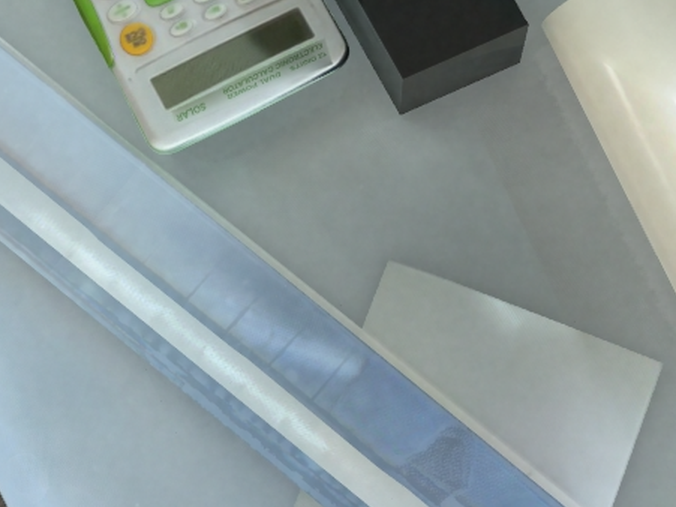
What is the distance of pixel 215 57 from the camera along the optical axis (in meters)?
1.665

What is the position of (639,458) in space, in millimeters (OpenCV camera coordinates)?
(148, 101, 1664)

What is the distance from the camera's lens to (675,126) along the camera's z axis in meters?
1.607

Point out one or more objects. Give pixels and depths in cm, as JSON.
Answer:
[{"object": "long flat strip", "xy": [3, 182], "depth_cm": 167.9}, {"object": "black block", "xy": [423, 18], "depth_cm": 160.4}]

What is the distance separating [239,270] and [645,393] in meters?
0.209

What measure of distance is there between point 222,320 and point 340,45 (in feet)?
0.483

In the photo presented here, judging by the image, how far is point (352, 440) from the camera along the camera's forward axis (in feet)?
5.439

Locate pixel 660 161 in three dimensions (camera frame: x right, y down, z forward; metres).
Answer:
(0.154, -0.044, 1.612)

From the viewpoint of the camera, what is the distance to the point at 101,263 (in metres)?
1.673

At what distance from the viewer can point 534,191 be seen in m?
1.685

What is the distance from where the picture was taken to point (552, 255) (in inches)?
66.14

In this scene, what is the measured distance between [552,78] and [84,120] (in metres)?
0.235

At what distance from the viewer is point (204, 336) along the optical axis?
65.60 inches

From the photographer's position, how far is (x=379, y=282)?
5.493 feet

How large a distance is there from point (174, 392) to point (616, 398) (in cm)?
21.8
